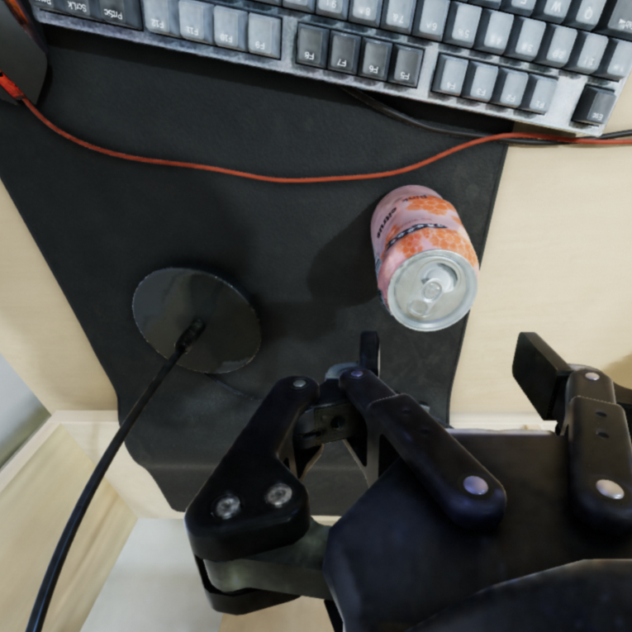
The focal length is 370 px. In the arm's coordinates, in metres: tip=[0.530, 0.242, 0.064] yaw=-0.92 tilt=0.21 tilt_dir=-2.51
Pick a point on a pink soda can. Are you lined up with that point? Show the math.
Pink soda can: pixel (425, 292)
Spot straight below the gripper: (428, 283)
Gap right in the image ≈ -0.001 m
Gap up in the image ≈ -0.007 m
Image right, in the arm's axes = (cos(yaw), sin(yaw)) = (cos(-0.92), sin(-0.92)) = (0.606, -0.796)
Image up, in the arm's axes = (-sin(yaw), cos(yaw)) = (0.796, 0.606)
Move = gap right × image right + gap up × image up = -0.001 × (0.606, -0.796) + (-0.007) × (0.796, 0.606) = (-0.006, -0.003) m
New position = tip + move = (0.530, 0.242) + (-0.006, -0.003) = (0.524, 0.239) m
Length of the move = √((-0.006)² + (-0.003)²) = 0.007 m
Lined up (within 0.02 m)? 0.007 < 0.02, so yes
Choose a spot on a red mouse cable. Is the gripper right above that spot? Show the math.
Red mouse cable: pixel (630, 140)
Spot straight below the gripper: (428, 283)
Gap right in the image ≈ 0.151 m
Gap up in the image ≈ 0.057 m
Image right, in the arm's axes = (cos(yaw), sin(yaw)) = (cos(-0.92), sin(-0.92)) = (0.606, -0.796)
Image up, in the arm's axes = (-sin(yaw), cos(yaw)) = (0.796, 0.606)
Move = gap right × image right + gap up × image up = 0.151 × (0.606, -0.796) + 0.057 × (0.796, 0.606) = (0.137, -0.086) m
New position = tip + move = (0.530, 0.242) + (0.137, -0.086) = (0.667, 0.156) m
Length of the move = √(0.137² + (-0.086)²) = 0.162 m
Lined up (within 0.02 m)? 0.162 ≥ 0.02, so no
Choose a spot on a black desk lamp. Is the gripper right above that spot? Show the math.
Black desk lamp: pixel (204, 305)
Spot straight below the gripper: (428, 283)
Gap right in the image ≈ -0.190 m
Gap up in the image ≈ -0.074 m
Image right, in the arm's axes = (cos(yaw), sin(yaw)) = (cos(-0.92), sin(-0.92)) = (0.606, -0.796)
Image up, in the arm's axes = (-sin(yaw), cos(yaw)) = (0.796, 0.606)
Move = gap right × image right + gap up × image up = -0.190 × (0.606, -0.796) + (-0.074) × (0.796, 0.606) = (-0.174, 0.106) m
New position = tip + move = (0.530, 0.242) + (-0.174, 0.106) = (0.356, 0.348) m
Length of the move = √((-0.174)² + 0.106²) = 0.204 m
Lined up (within 0.02 m)? 0.204 ≥ 0.02, so no
